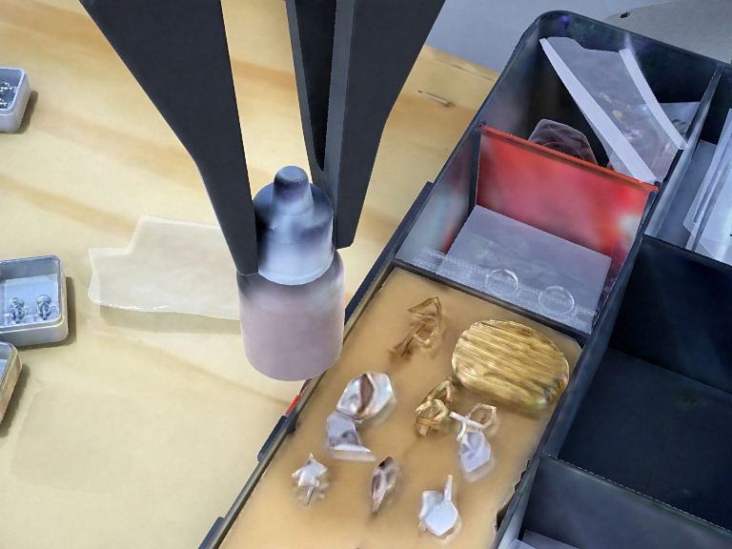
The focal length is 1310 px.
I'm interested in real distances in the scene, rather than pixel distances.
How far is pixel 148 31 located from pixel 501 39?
1566 mm

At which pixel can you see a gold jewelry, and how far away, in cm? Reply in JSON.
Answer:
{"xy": [492, 353], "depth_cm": 30.6}

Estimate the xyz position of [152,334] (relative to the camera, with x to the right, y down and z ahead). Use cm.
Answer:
(-6.1, 1.7, 37.3)

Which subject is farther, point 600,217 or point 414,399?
point 600,217

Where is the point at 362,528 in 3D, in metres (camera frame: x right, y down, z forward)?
(-0.001, 0.055, 0.282)

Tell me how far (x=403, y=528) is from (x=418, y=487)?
0.42 inches

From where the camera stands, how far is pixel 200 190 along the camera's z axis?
1.337 feet

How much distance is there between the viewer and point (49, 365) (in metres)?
0.36

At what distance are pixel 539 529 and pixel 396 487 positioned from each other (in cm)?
4.7

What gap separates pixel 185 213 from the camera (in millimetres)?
401

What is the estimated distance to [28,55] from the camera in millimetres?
443

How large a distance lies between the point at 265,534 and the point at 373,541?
0.076 ft

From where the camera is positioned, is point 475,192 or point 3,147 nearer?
point 475,192

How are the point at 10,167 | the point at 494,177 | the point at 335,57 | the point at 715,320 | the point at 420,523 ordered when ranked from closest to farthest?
1. the point at 335,57
2. the point at 420,523
3. the point at 715,320
4. the point at 494,177
5. the point at 10,167

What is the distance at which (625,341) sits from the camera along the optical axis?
367mm

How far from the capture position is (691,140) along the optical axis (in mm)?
367

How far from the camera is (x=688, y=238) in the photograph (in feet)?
1.19

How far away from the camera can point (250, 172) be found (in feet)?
1.35
